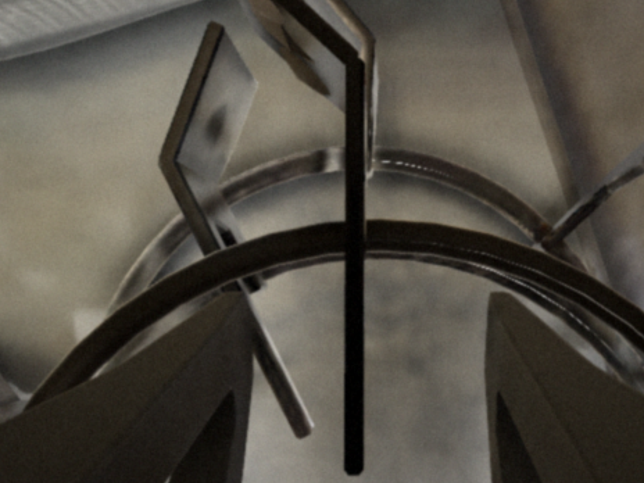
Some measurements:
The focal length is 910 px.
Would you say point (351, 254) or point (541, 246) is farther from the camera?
Point (541, 246).
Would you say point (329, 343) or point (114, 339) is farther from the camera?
Point (329, 343).
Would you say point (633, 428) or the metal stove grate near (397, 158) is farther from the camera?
The metal stove grate near (397, 158).
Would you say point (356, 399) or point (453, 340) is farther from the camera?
Point (453, 340).
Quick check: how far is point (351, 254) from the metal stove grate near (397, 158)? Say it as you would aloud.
One hundred thirty millimetres.
